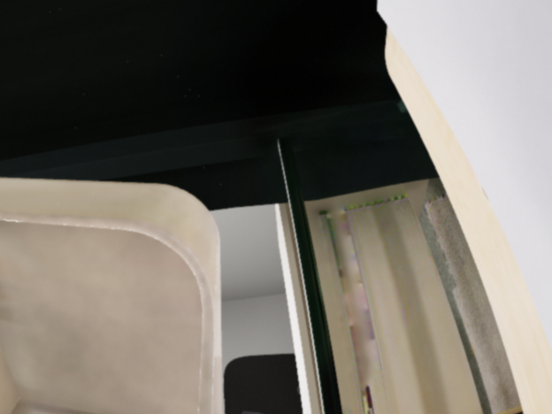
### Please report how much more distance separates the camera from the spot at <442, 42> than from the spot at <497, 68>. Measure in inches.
around 2.7 inches

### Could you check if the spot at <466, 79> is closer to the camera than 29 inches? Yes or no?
yes

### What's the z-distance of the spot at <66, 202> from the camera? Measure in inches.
around 4.3 inches

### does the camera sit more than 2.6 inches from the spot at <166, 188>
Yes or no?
yes

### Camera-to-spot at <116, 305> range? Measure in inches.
around 6.5 inches

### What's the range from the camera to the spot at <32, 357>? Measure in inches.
around 7.1 inches

